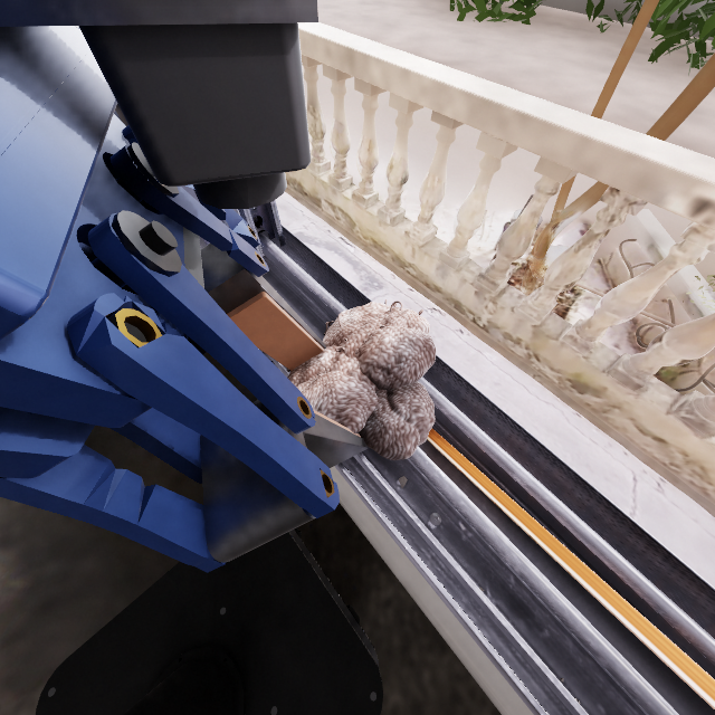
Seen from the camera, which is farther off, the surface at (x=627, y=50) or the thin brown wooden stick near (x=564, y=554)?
the surface at (x=627, y=50)
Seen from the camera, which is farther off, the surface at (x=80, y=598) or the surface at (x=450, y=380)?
the surface at (x=80, y=598)
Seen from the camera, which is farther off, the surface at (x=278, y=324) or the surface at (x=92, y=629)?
the surface at (x=92, y=629)
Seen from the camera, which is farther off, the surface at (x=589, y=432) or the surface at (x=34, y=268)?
the surface at (x=589, y=432)
